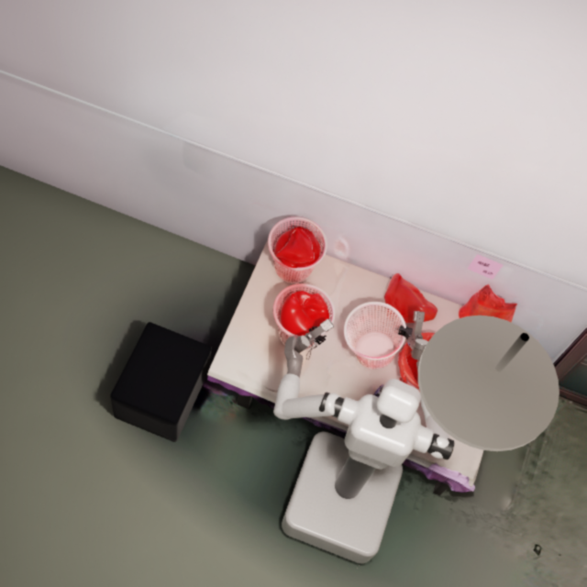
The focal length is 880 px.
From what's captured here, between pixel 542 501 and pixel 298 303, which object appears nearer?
pixel 298 303

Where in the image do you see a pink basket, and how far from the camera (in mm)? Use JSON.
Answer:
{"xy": [369, 345], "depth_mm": 4425}

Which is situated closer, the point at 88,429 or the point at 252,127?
the point at 252,127

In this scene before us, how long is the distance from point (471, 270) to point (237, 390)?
1310 mm

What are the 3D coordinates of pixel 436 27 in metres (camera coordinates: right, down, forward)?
(0.515, -0.962, 3.189)

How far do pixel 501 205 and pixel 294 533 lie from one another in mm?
1853

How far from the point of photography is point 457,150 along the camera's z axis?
370.0cm

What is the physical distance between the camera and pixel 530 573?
453.0cm

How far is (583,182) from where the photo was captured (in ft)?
11.76

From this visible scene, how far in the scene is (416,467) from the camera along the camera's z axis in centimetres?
435.0

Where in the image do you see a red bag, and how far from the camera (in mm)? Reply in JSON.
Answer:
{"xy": [297, 252], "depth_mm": 4313}

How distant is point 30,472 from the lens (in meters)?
4.45

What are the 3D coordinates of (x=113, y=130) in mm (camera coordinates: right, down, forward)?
(-919, -830, 4501)

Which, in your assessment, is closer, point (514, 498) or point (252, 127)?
point (252, 127)

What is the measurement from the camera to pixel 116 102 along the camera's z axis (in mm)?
4283

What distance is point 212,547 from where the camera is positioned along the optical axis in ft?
14.42

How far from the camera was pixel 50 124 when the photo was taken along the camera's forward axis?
466.2 centimetres

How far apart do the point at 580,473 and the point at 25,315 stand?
3150 mm

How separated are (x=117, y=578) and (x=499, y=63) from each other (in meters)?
2.93
